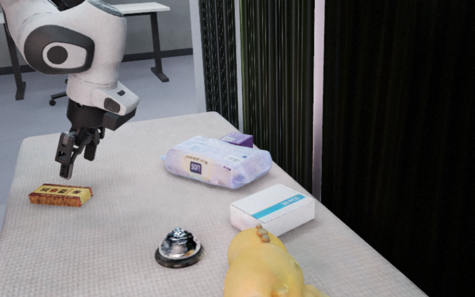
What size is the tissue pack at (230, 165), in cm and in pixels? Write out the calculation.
True size ≈ 22.8 cm
Edges: (167, 151), (265, 173)
Size in the image = √((265 − 167)² + (173 − 151)²) = 100 px
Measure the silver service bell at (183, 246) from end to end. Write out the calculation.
True size ≈ 6.8 cm
Edges: (167, 267), (193, 234)
Size in the image = √((193 − 167)² + (267 − 234)²) = 42 px
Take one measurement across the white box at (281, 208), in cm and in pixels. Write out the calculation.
True size ≈ 14.5 cm
Edges: (236, 227), (309, 197)
Size in the image = √((309 − 236)² + (227 − 197)²) = 79 px
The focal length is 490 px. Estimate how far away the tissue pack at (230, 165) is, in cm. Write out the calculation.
Distance = focal length × true size / size in the image = 490 × 22.8 / 100 = 111.7 cm
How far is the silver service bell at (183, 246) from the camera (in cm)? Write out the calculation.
Distance = focal length × true size / size in the image = 490 × 6.8 / 42 = 79.3 cm
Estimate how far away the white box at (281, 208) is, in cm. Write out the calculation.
Distance = focal length × true size / size in the image = 490 × 14.5 / 79 = 89.9 cm
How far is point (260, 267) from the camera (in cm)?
61.5
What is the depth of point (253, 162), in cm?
104.5
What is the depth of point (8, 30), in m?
0.866
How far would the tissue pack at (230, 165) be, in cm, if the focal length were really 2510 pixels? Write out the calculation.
Distance = focal length × true size / size in the image = 2510 × 22.8 / 100 = 572.3 cm
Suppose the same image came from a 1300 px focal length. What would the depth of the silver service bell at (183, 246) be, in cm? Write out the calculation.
Distance = focal length × true size / size in the image = 1300 × 6.8 / 42 = 210.5 cm
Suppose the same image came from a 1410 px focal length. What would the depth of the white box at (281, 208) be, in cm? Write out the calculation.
Distance = focal length × true size / size in the image = 1410 × 14.5 / 79 = 258.8 cm
